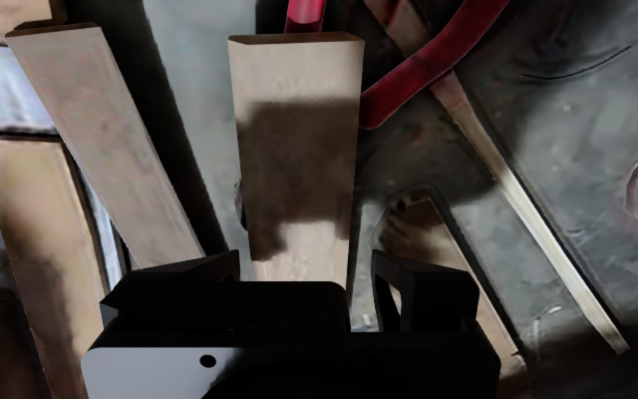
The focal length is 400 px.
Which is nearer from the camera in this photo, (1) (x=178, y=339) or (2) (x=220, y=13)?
(1) (x=178, y=339)

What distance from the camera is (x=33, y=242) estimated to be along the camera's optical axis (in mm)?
193

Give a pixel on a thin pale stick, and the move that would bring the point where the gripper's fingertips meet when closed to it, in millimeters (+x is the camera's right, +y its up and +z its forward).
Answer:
[519,199], offset (114, 31, 13)

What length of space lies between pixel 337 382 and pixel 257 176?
9.6 centimetres

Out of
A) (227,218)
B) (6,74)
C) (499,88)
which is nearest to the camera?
(6,74)

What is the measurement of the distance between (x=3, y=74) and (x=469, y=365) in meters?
0.188

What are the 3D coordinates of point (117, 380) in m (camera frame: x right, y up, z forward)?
(-0.050, -0.045, 0.099)

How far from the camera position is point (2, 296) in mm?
216

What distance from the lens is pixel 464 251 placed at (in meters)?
0.239

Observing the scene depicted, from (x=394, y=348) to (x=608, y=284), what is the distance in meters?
0.246

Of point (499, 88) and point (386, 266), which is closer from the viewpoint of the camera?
point (386, 266)

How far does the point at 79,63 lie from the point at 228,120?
60 millimetres

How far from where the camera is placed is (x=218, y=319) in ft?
0.358

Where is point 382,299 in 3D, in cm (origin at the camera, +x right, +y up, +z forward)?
(2.8, -4.5, 18.2)

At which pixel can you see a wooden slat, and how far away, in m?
[307,178], 0.172 m

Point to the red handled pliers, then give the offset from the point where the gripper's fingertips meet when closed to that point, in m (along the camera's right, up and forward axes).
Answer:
[413, 79], offset (0.044, 0.078, -0.044)

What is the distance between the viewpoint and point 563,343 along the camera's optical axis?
0.989ft

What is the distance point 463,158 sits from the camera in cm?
20.3

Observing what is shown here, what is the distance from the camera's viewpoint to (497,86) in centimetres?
18.3

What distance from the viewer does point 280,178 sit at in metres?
0.170
